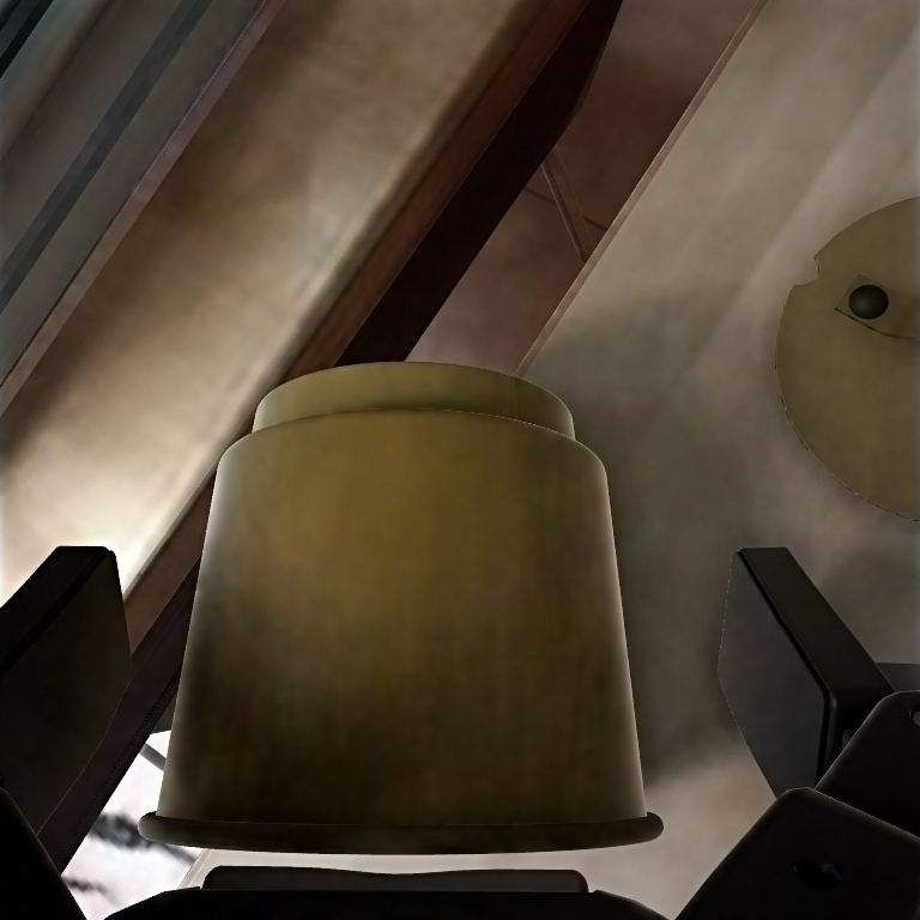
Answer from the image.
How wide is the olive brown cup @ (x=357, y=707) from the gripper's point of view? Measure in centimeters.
~6 centimetres.

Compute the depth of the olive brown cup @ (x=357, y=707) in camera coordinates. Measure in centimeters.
~10 centimetres.

